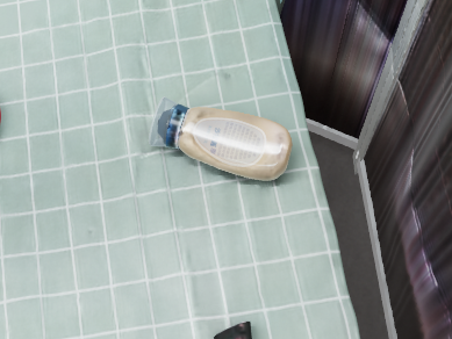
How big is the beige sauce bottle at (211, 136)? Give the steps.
Physical size ≈ 15.1 cm
Endpoints: (152, 122), (289, 156)
Size in the image = √((289 − 152)² + (156 − 122)²) = 141 px
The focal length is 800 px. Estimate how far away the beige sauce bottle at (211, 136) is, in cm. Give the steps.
Depth = focal length × physical size / size in the image = 800 × 15.1 / 141 = 85.7 cm
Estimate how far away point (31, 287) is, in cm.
85.5
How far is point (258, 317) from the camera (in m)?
0.819
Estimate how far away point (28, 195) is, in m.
0.906
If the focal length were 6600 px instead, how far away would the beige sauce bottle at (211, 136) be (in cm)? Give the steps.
Depth = focal length × physical size / size in the image = 6600 × 15.1 / 141 = 706.8 cm
